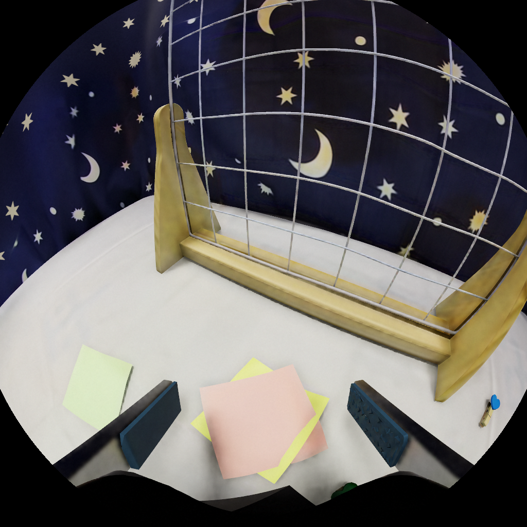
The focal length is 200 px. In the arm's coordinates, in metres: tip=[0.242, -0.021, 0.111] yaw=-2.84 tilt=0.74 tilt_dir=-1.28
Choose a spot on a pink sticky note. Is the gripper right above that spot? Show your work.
Pink sticky note: at (282, 402)
Spot straight below the gripper: (263, 414)
Error right in the picture ≈ 0.014 m
Error up in the picture ≈ 0.009 m
Picture right, in the arm's axes = (cos(yaw), sin(yaw)) = (cos(-2.84), sin(-2.84)) = (-0.955, -0.297)
Picture up, in the arm's axes = (-sin(yaw), cos(yaw)) = (0.297, -0.955)
Move = error right × picture right + error up × picture up = 0.014 × (-0.955, -0.297) + 0.009 × (0.297, -0.955) = (-0.011, -0.013) m
Goal = tip + move = (0.242, -0.021) + (-0.011, -0.013) = (0.231, -0.034) m
Length of the move = √((-0.011)² + (-0.013)²) = 0.017 m
Lined up (within 0.02 m)? 0.017 < 0.02, so yes
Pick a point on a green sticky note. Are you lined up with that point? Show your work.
Green sticky note: at (105, 383)
Spot straight below the gripper: (263, 414)
Error right in the picture ≈ -0.147 m
Error up in the picture ≈ 0.002 m
Picture right, in the arm's axes = (cos(yaw), sin(yaw)) = (cos(-2.84), sin(-2.84)) = (-0.955, -0.297)
Picture up, in the arm's axes = (-sin(yaw), cos(yaw)) = (0.297, -0.955)
Move = error right × picture right + error up × picture up = -0.147 × (-0.955, -0.297) + 0.002 × (0.297, -0.955) = (0.141, 0.042) m
Goal = tip + move = (0.242, -0.021) + (0.141, 0.042) = (0.383, 0.021) m
Length of the move = √(0.141² + 0.042²) = 0.147 m
Lined up (within 0.02 m)? 0.147 ≥ 0.02, so no
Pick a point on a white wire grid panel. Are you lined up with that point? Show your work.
White wire grid panel: at (300, 277)
Spot straight below the gripper: (263, 414)
Error right in the picture ≈ 0.037 m
Error up in the picture ≈ 0.123 m
Picture right, in the arm's axes = (cos(yaw), sin(yaw)) = (cos(-2.84), sin(-2.84)) = (-0.955, -0.297)
Picture up, in the arm's axes = (-sin(yaw), cos(yaw)) = (0.297, -0.955)
Move = error right × picture right + error up × picture up = 0.037 × (-0.955, -0.297) + 0.123 × (0.297, -0.955) = (0.001, -0.128) m
Goal = tip + move = (0.242, -0.021) + (0.001, -0.128) = (0.243, -0.149) m
Length of the move = √(0.001² + (-0.128)²) = 0.128 m
Lined up (within 0.02 m)? 0.128 ≥ 0.02, so no
